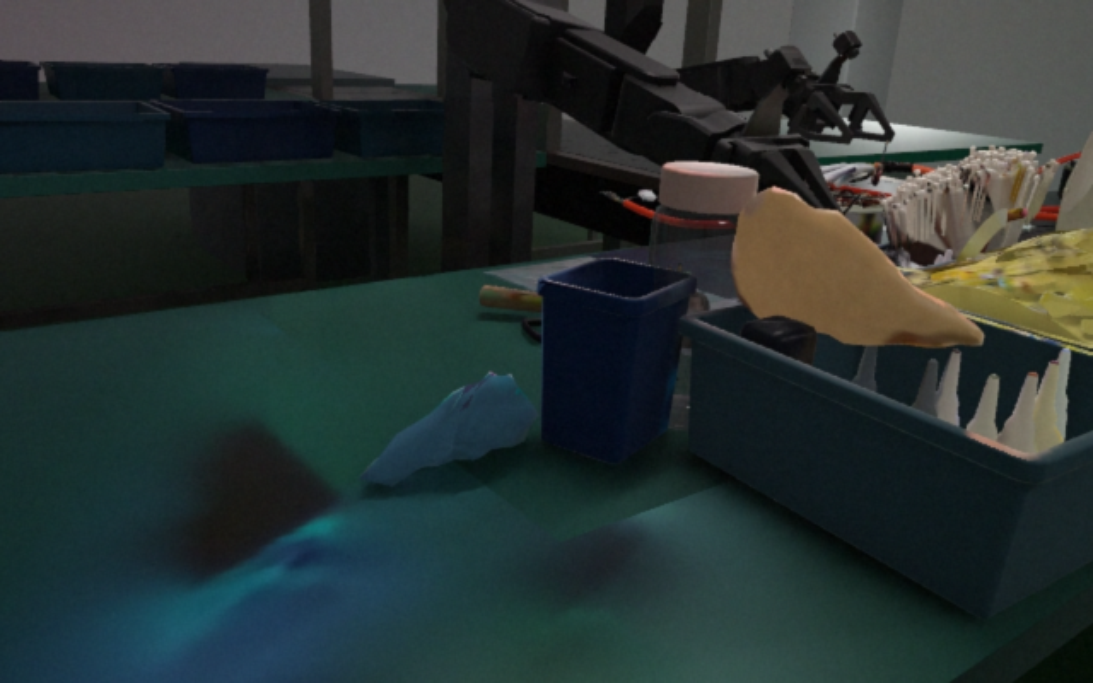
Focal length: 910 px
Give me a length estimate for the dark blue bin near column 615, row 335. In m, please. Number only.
0.139

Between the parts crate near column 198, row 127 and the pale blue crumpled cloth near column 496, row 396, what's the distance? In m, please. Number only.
1.236

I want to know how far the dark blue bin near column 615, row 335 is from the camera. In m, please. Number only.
0.540

